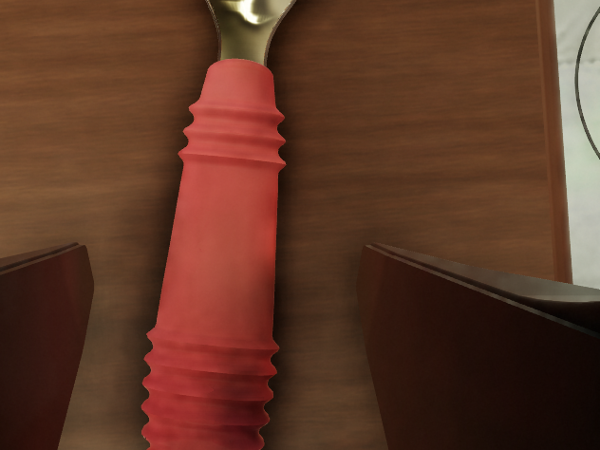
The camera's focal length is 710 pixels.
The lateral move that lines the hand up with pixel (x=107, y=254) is 2.3 cm left.
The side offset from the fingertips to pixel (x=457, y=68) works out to 4.4 cm right.
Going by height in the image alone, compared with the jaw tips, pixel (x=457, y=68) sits higher.
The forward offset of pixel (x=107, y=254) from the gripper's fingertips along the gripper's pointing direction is 0.8 cm.
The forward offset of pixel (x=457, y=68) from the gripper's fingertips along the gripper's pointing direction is 3.2 cm.
